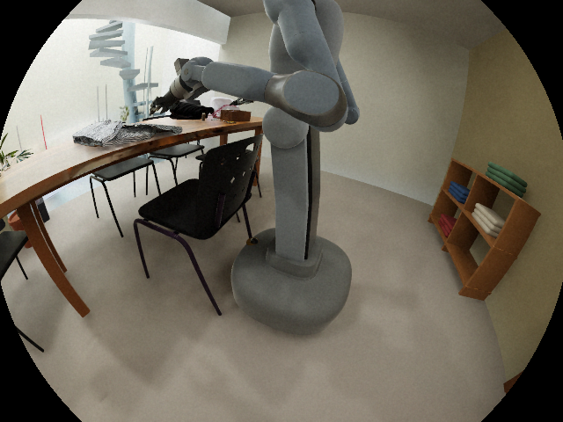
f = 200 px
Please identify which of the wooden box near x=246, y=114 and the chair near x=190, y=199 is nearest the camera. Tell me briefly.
The chair, it seems.

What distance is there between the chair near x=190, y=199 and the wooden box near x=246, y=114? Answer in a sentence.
The distance is about 0.88 meters.

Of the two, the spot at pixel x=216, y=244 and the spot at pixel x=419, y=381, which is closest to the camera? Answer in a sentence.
The spot at pixel x=419, y=381 is nearer the lens.

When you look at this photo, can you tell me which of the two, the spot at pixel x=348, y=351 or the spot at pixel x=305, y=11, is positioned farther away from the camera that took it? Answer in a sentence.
The spot at pixel x=348, y=351 is more distant.

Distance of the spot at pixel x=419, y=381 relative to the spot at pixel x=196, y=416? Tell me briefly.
About 1.00 meters, straight-line.

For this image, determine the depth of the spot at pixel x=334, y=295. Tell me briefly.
Roughly 0.74 meters.

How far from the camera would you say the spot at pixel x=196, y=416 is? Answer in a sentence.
The spot at pixel x=196, y=416 sits about 0.41 meters away.

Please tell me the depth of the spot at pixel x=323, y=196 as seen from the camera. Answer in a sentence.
I'd say 2.24 meters.

